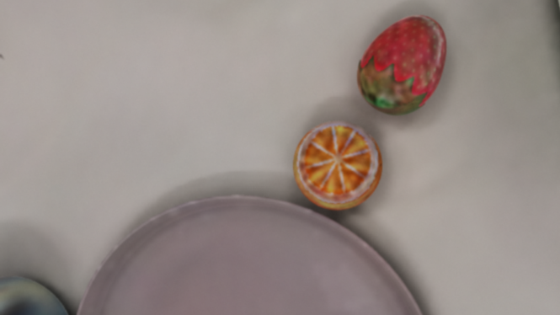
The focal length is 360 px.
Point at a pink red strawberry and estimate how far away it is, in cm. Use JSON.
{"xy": [403, 76], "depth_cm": 19.9}
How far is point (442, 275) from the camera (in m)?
0.248
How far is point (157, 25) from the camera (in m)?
0.262
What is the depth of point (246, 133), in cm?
25.9
